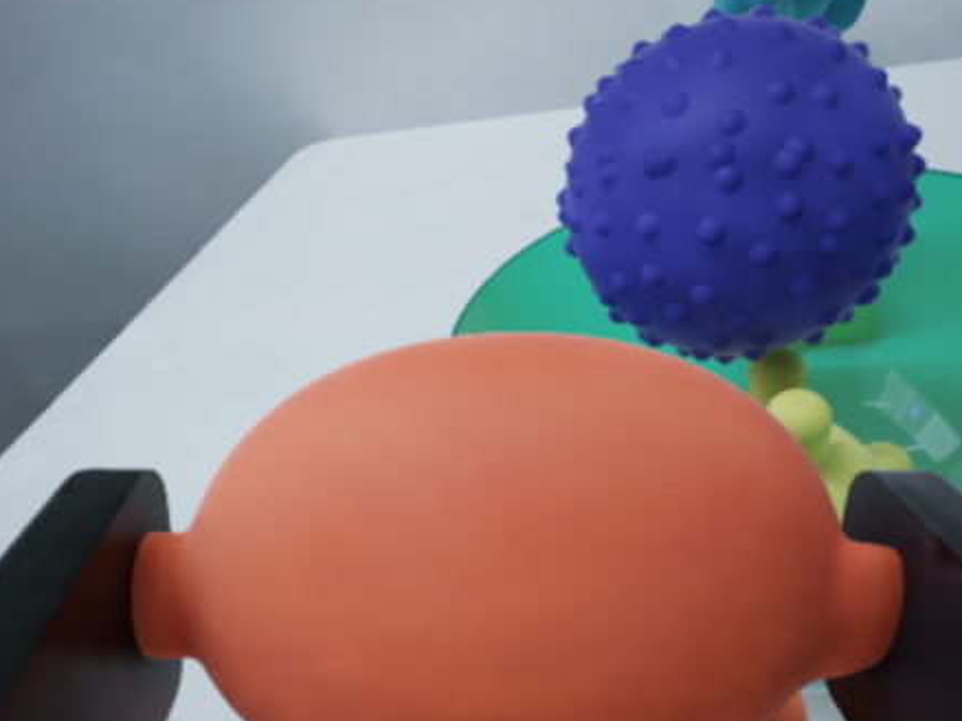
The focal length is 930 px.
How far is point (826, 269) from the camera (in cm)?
20.1
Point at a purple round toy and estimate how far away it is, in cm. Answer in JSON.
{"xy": [780, 231], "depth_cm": 19.6}
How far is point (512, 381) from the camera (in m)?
0.07
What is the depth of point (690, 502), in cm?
6.2
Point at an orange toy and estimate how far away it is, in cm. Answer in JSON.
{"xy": [420, 561], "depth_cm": 6.1}
